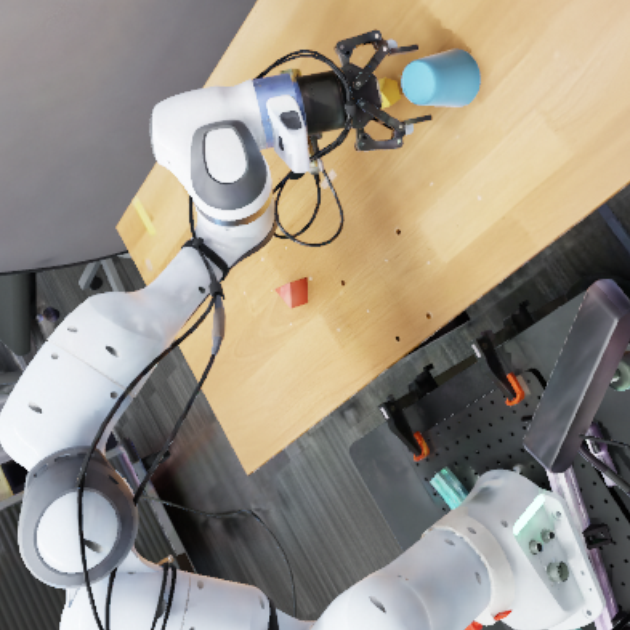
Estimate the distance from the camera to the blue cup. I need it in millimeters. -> Approx. 1032 mm.
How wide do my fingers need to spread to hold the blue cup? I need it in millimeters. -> Approx. 69 mm.
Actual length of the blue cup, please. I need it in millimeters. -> Approx. 104 mm.
